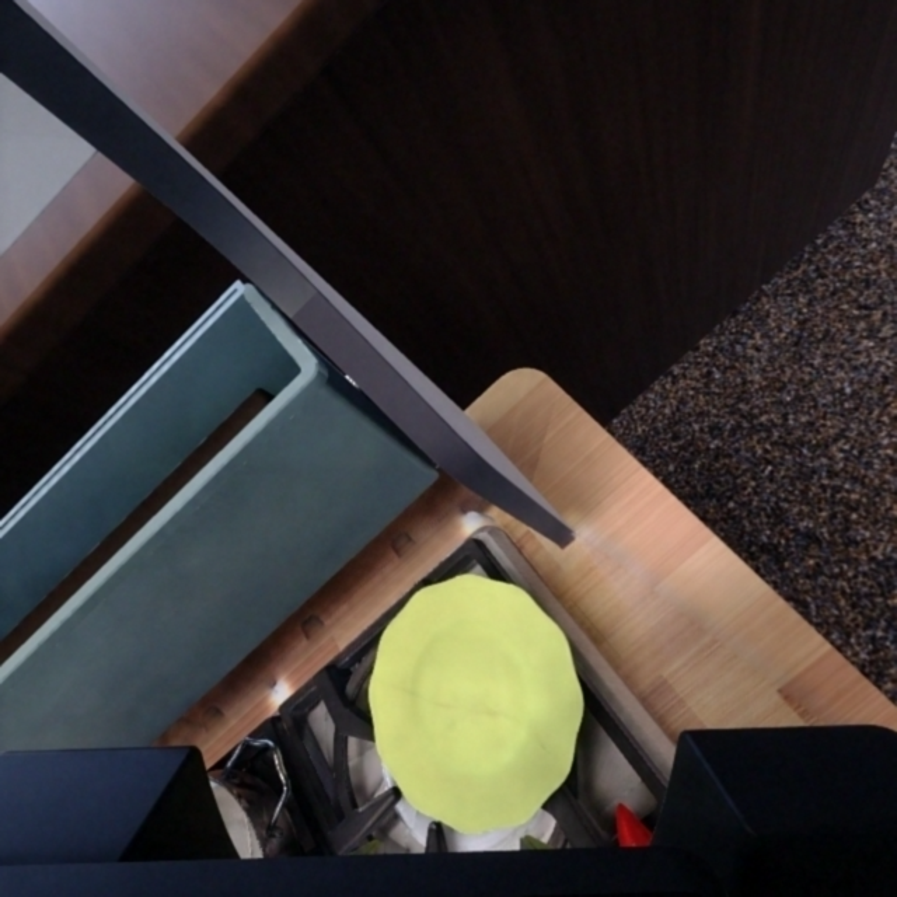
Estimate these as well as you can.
> Tell me how to nudge the arm so it's aiming right at the point at (506, 527). Measure in millimeters. Use a full sentence.
To line the gripper up with the point at (506, 527), it should move 31 millimeters to the right and 19 millimeters up.
> Tell me how to nudge the arm so it's aiming right at the point at (150, 136). Measure in millimeters. Use a full sentence.
To line the gripper up with the point at (150, 136), it should move 60 millimeters to the left and 162 millimeters up.
> Which one's nearer to the gripper jaws — the yellow green plate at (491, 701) or the point at (341, 622)? Use a full sentence.
Of the yellow green plate and the point at (341, 622), the one with less distance to the fingertips is the yellow green plate.
> How far forward along the gripper's axis does the point at (506, 527) sit relative to the gripper's fingertips? Measure in millimeters. Use a full sentence.
Along the tool axis, the point at (506, 527) sits beyond the tool tip by 162 millimeters.
> Quick check: fingertips to the point at (150, 136), along the approach axis, how far? Measure in millimeters. Use a full sentence.
Only counting the approach direction, the point at (150, 136) is forward of the fingertip plane by 15 millimeters.
